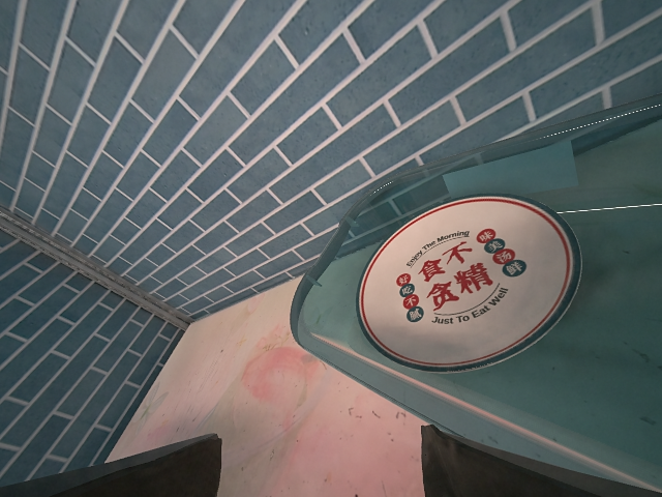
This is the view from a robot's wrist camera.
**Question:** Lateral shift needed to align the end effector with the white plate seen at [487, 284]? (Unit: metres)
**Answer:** right: 0.140 m

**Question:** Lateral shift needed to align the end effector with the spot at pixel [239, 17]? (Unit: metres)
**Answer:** left: 0.096 m

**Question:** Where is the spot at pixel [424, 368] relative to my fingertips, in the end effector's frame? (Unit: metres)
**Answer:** right: 0.073 m, down: 0.021 m, forward: 0.136 m

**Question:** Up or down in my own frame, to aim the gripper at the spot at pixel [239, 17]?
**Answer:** up

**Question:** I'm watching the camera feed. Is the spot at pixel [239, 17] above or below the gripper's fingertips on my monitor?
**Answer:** above

